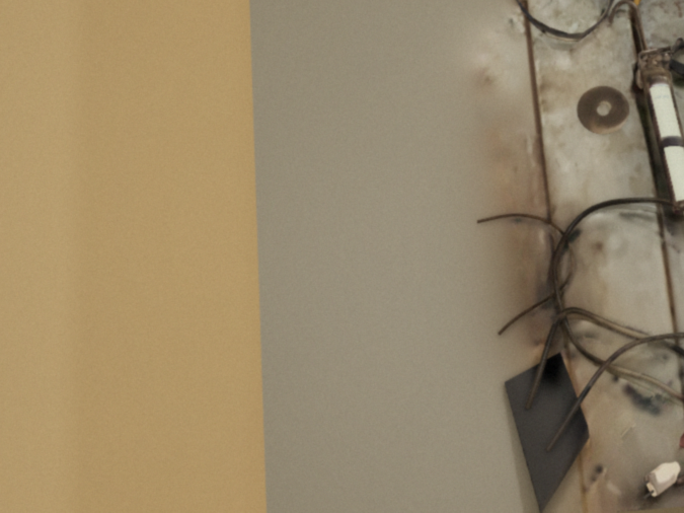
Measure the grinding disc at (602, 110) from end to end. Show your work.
Actual span ≈ 9.1 cm
Opposite edges: (576, 110), (629, 110)
Apparent span = 629 - 576 = 53 px
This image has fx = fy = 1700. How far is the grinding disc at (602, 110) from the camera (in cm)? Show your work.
Depth = focal length * actual span / apparent span = 1700 * 9.1 / 53 = 291.9 cm
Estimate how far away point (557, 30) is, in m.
2.998
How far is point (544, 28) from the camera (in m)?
3.003
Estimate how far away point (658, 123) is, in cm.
291.0
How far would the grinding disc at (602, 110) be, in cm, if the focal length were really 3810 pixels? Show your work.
Depth = focal length * actual span / apparent span = 3810 * 9.1 / 53 = 654.2 cm
